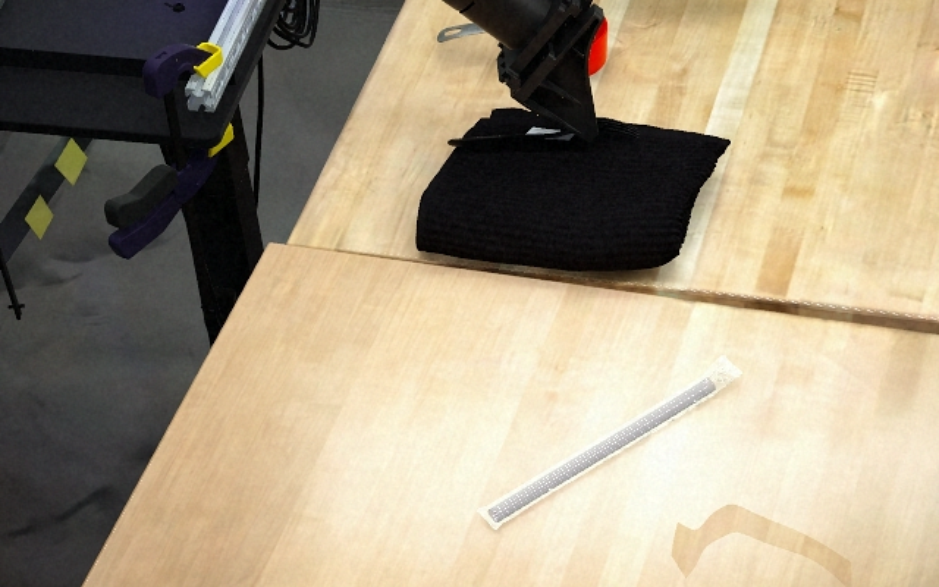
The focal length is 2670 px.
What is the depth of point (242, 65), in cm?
251.5
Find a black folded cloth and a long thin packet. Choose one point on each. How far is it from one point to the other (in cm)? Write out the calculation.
Black folded cloth: pixel (581, 190), depth ≈ 217.7 cm
Long thin packet: pixel (678, 402), depth ≈ 201.4 cm
Offset in the image plane ≈ 17.9 cm
Depth offset = 217.7 − 201.4 = 16.3 cm
Distance = √(offset in the image plane² + depth offset²) = √(17.9² + 16.3²) = 24.2 cm
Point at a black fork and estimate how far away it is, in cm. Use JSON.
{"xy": [455, 141], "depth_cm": 222.6}
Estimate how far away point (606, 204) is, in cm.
214.7
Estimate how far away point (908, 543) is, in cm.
190.3
